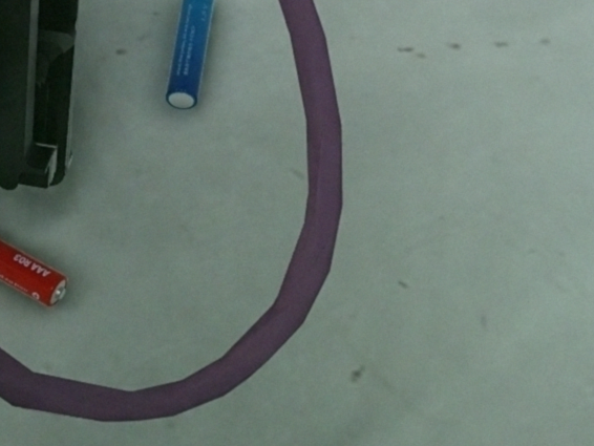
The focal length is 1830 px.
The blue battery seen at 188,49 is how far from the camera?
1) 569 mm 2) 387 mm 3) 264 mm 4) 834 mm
1) 569 mm
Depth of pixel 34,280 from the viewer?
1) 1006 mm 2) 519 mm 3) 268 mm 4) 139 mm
2) 519 mm
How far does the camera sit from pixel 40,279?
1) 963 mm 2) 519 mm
2) 519 mm
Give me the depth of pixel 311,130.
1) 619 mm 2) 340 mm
2) 340 mm
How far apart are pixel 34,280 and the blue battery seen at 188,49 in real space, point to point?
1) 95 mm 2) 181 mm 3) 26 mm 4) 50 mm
1) 95 mm
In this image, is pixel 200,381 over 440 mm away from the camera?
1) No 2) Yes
1) No
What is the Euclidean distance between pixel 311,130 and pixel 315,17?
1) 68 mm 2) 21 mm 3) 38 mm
2) 21 mm
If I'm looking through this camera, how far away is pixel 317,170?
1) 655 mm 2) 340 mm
2) 340 mm
